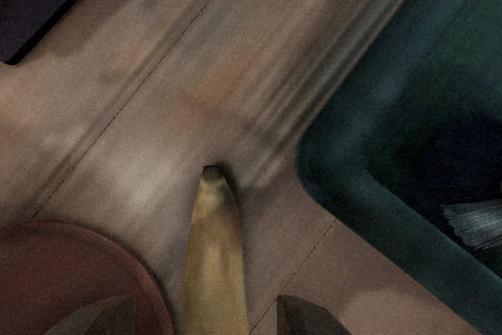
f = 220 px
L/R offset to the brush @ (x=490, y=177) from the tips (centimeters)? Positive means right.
13.4

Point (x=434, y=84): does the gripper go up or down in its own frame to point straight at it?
up

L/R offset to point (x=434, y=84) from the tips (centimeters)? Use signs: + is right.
13.5

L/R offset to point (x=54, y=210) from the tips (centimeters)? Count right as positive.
-10.0

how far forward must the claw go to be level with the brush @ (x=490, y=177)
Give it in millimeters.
29

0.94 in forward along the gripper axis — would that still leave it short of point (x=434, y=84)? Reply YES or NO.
YES

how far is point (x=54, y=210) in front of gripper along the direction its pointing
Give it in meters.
0.061

